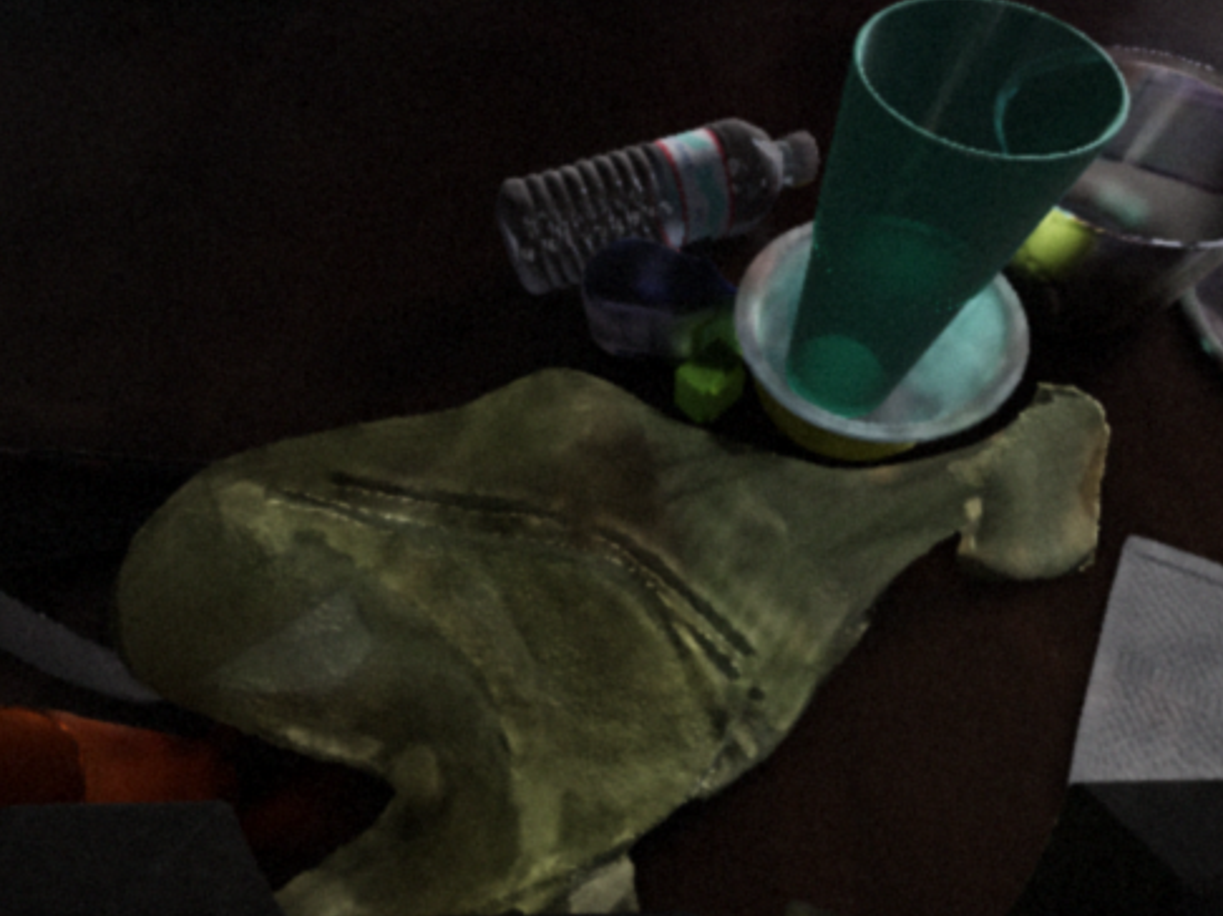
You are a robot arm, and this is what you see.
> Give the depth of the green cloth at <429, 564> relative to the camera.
24.8 centimeters
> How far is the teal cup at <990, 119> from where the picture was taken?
23.2 centimeters
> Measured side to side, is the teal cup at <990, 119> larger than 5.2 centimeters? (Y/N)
Y
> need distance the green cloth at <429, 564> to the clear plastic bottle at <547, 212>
19.7 centimeters
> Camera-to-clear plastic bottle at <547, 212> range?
31.8 centimeters
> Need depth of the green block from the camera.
30.7 centimeters
